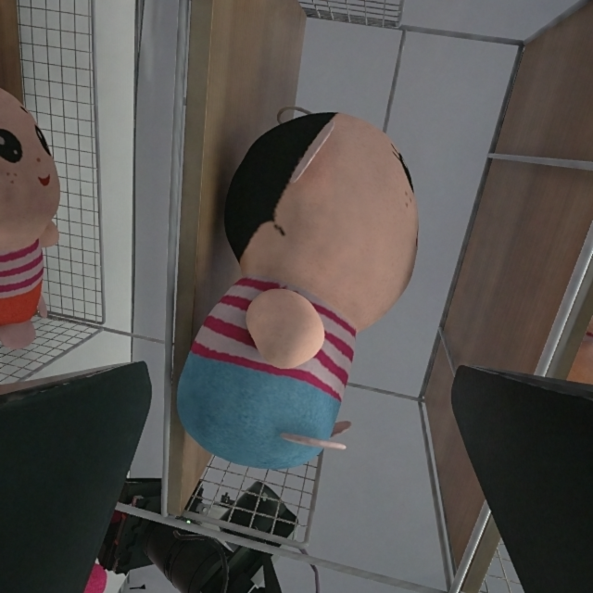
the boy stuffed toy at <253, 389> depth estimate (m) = 0.17
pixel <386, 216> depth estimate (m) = 0.18
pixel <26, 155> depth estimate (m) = 0.28
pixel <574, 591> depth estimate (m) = 0.07
